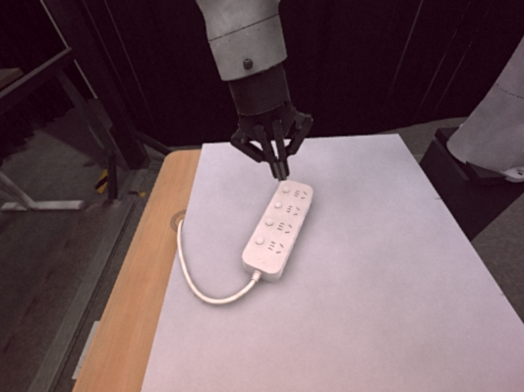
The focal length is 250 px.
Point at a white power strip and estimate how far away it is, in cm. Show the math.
Pixel: (261, 247)
Endpoints: (258, 223), (295, 239)
Span in pixels = √((295 − 258)² + (239 − 223)²) = 40 px
Real span ≈ 6.9 cm
Distance = focal length × real span ÷ span in pixels = 250 × 6.9 ÷ 40 = 43.1 cm
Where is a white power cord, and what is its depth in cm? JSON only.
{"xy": [234, 297], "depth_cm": 38.0}
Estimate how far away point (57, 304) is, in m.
1.16
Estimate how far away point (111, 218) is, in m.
1.47
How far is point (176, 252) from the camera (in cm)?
46.3
